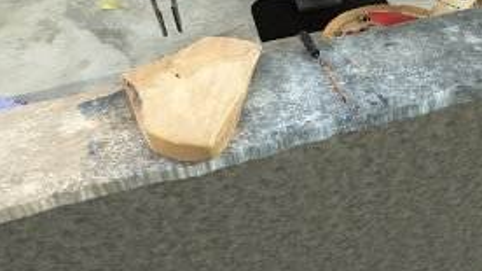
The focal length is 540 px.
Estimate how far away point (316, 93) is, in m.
1.063
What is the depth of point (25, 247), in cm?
95.7
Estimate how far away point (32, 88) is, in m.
2.264
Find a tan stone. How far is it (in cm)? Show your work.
Pixel: (198, 112)
Edge pixels: (139, 128), (252, 80)
Size in pixels = sqrt((252 - 139)**2 + (128 - 80)**2) = 123 px
Real size ~ 22.5 cm
Distance = focal length * real size / size in pixels = 540 * 22.5 / 123 = 98.8 cm
